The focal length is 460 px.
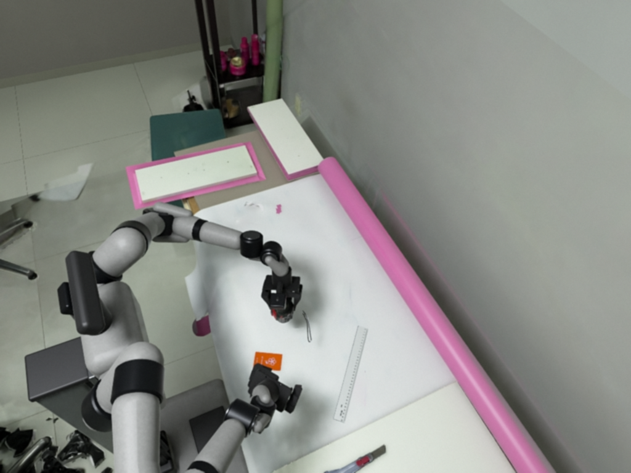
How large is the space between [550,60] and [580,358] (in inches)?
33.59

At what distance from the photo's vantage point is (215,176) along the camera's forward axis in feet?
6.061

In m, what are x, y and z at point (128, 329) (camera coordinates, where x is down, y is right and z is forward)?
(0.193, -0.386, 0.943)

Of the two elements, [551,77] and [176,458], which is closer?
[551,77]

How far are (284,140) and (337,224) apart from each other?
0.479 metres

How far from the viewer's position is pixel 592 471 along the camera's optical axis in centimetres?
145.6

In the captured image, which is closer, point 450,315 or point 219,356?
point 219,356

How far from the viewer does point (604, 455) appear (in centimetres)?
138.7

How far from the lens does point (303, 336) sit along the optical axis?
1476mm

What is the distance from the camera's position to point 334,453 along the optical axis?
1257 millimetres

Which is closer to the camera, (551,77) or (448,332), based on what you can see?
(551,77)

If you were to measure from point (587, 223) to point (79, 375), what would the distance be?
1282 millimetres

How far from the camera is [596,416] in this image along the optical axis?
1.368 meters

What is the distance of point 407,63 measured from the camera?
169.7cm

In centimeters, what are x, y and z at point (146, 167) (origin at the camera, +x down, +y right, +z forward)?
(-28.5, -69.6, 187.8)

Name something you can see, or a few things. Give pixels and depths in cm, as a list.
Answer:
- pink roll [431,314]: 145.4 cm
- black debris [81,446]: 197.2 cm
- white board [190,174]: 184.6 cm
- black scrap [15,440]: 200.7 cm

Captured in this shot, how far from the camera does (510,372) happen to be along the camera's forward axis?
1.699m

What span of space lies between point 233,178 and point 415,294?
85.7 centimetres
